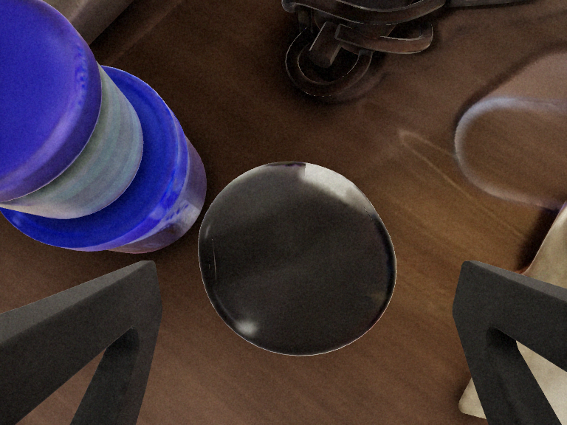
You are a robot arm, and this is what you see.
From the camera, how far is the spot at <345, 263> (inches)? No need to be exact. 4
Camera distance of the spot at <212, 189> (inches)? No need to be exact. 9
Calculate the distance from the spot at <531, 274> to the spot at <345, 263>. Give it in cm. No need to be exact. 15
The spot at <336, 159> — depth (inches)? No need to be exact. 9
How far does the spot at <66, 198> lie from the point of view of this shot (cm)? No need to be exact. 13
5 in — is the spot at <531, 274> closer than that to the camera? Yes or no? No
